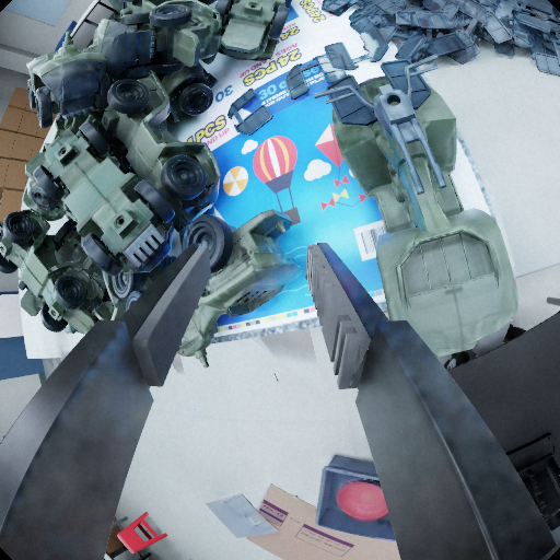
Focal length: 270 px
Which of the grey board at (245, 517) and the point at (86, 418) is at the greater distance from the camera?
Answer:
The grey board at (245, 517) is deeper.
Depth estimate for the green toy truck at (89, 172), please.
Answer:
It's 19.7 centimeters away.
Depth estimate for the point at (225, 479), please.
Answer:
The point at (225, 479) sits about 124.3 centimeters away.
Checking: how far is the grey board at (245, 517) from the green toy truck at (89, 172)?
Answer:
Approximately 185.7 centimeters.
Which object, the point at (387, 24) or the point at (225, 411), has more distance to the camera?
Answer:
It would be the point at (225, 411).
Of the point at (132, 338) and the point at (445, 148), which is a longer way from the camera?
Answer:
Looks like the point at (445, 148).
